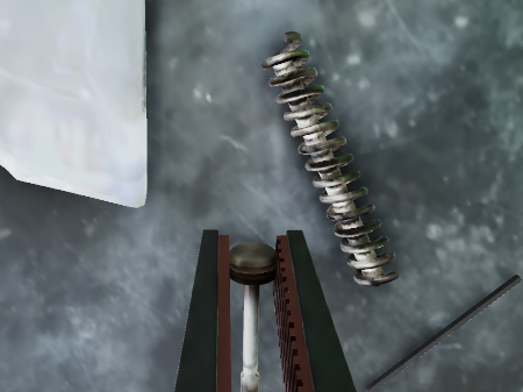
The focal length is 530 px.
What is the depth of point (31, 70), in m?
0.181
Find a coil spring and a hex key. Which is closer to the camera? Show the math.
Coil spring: at (283, 58), depth: about 17.8 cm
Hex key: at (373, 386), depth: about 20.8 cm
Depths: 17.8 < 20.8
Answer: coil spring
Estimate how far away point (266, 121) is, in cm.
19.8
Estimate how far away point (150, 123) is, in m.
0.198
